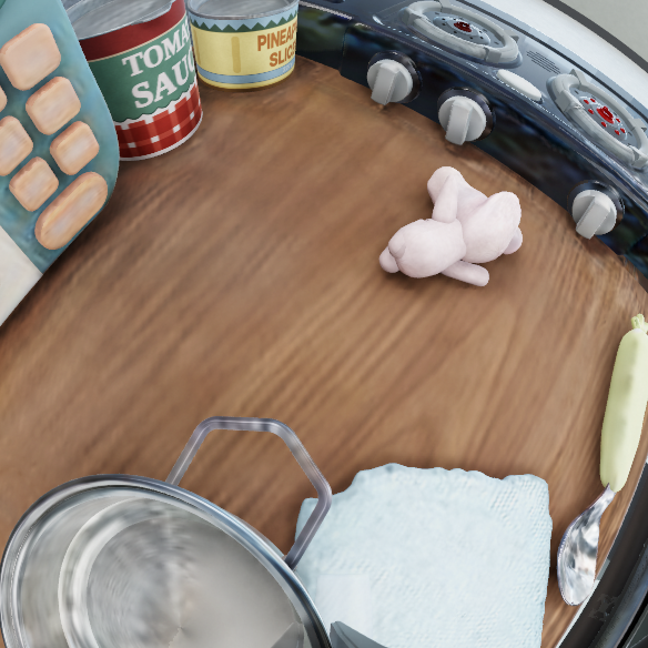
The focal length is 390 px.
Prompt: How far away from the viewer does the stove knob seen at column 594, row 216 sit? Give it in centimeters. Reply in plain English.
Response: That's 18.2 centimeters.

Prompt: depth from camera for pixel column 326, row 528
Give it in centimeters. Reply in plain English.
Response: It's about 12.4 centimeters away.

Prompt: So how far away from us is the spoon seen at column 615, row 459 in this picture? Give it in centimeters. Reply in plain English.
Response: It's roughly 13.7 centimeters from the lens.

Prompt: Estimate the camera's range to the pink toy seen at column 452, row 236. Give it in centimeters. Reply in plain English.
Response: About 16.0 centimeters.

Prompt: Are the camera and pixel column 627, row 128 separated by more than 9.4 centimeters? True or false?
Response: true

